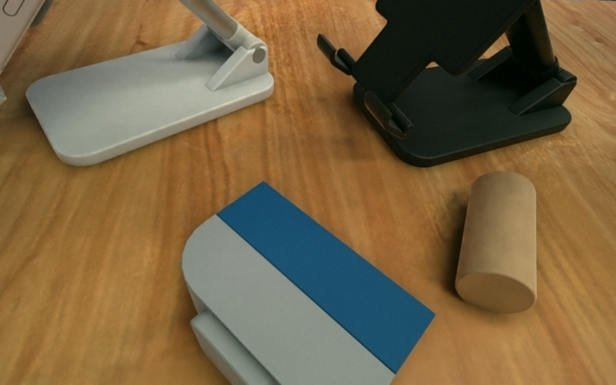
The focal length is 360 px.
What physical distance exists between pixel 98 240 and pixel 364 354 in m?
0.105

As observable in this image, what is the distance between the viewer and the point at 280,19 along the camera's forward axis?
0.262 meters

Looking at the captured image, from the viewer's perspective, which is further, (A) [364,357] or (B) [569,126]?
(B) [569,126]

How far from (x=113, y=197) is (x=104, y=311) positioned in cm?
4.9

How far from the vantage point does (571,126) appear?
204 millimetres

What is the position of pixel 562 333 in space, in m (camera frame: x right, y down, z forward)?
(0.088, 0.049, 0.124)

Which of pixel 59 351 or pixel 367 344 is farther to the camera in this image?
pixel 59 351

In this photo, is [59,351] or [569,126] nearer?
[59,351]

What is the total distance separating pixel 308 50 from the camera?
0.236m

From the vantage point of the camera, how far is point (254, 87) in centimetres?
19.1

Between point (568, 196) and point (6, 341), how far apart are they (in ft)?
0.741

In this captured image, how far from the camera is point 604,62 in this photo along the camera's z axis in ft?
0.853

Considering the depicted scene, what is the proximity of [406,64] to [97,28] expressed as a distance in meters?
0.203

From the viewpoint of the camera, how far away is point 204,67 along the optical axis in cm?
19.9

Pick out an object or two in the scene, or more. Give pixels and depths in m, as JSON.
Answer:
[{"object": "black phone stand", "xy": [440, 30], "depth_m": 0.142}, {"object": "small wooden cylinder", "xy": [512, 269], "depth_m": 0.111}, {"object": "white phone stand", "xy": [153, 102], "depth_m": 0.175}]

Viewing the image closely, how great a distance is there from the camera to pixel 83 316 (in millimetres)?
114

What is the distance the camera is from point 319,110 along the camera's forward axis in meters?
0.194

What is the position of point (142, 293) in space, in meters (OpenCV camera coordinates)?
(-0.056, 0.034, 0.120)
